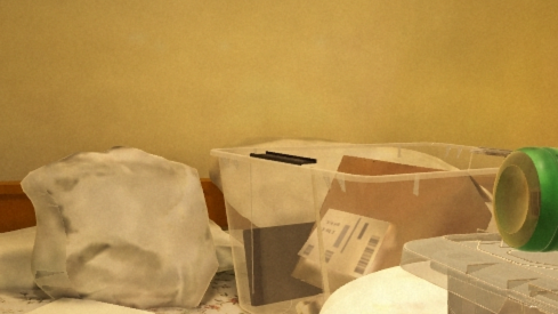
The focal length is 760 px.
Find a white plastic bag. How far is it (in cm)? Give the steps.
Pixel: (145, 223)
Edge pixels: (34, 241), (208, 220)
Apparent size = √((208 - 34)² + (241 - 220)²) = 175 px
Actual size ≈ 26.7 cm
Distance from the camera = focal length · actual size / apparent size = 760 · 26.7 / 175 = 116.0 cm
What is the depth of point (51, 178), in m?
1.103
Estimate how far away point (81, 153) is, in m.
1.132
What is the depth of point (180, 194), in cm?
118.6
